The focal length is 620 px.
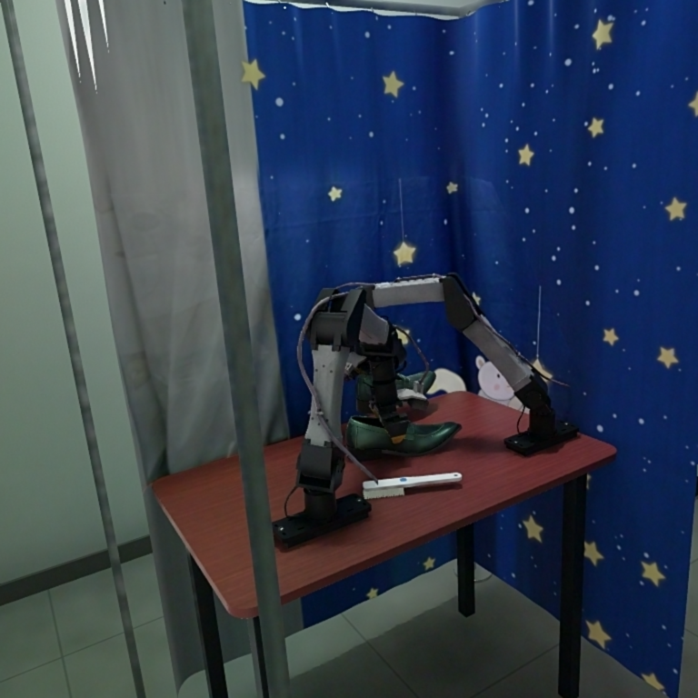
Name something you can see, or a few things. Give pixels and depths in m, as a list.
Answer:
- white shoe brush (383,489): 1.321 m

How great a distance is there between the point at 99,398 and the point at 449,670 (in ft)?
4.936

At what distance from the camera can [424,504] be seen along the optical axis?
1.280m

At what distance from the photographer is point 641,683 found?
1.715 m

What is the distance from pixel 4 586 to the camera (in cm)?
222.9

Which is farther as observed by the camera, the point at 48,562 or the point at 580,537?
the point at 48,562

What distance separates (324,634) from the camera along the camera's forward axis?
1981 mm

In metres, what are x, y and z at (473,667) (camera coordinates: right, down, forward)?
(0.362, 0.930, 1.810)

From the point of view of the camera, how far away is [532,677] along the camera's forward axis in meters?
1.760

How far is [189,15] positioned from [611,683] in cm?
192.4

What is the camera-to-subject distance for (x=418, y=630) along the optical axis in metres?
1.972

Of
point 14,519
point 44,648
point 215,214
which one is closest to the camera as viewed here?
point 215,214

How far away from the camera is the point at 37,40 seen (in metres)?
1.969

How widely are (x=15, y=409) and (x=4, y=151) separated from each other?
859mm

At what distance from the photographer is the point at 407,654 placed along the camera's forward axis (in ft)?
6.151

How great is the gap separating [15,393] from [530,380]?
5.624 feet

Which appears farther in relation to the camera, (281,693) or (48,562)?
(48,562)

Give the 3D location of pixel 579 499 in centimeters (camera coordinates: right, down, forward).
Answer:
(56.1, 36.6, 151.0)
